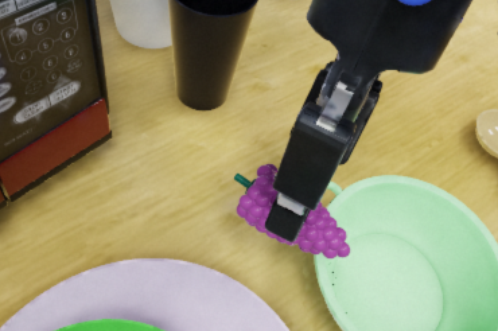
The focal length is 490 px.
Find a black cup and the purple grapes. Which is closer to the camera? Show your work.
Black cup: at (207, 70), depth ≈ 43.9 cm
Purple grapes: at (330, 236), depth ≈ 30.8 cm
Depths: 30.8 < 43.9
Closer to the camera: purple grapes
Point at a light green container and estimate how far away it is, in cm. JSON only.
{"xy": [452, 293], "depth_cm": 41.6}
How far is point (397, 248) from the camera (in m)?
0.440
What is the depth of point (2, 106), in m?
0.308
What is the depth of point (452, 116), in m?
0.553
